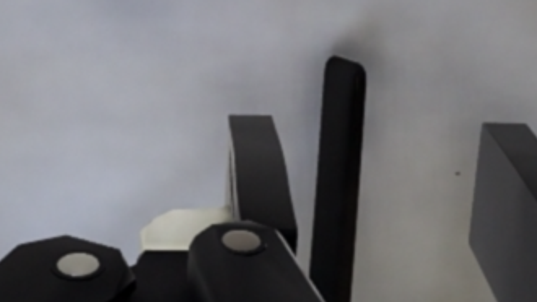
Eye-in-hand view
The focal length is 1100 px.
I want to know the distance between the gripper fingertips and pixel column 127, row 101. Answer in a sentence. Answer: The distance from the fingertips to pixel column 127, row 101 is 4.4 cm.
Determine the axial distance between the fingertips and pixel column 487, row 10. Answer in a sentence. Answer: The axial distance from the jaws to pixel column 487, row 10 is 1.1 cm.
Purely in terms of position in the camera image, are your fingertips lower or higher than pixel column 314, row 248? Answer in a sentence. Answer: The fingertips are higher in the camera image.
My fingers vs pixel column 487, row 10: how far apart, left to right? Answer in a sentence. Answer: The left-right offset of pixel column 487, row 10 with respect to the end effector is 1.9 cm to the right.
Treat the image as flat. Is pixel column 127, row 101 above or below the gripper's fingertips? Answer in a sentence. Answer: Pixel column 127, row 101 appears above the gripper's fingertips in the image.
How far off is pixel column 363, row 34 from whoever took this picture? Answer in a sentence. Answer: The distance between the camera and pixel column 363, row 34 comes out to 18.0 cm.
